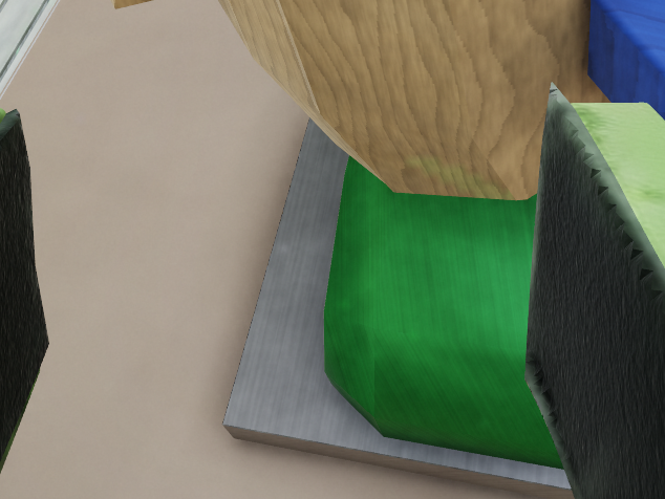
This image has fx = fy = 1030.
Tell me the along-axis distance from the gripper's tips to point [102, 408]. 0.198 metres.
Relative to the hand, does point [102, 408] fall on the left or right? Left.
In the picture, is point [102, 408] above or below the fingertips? Below.
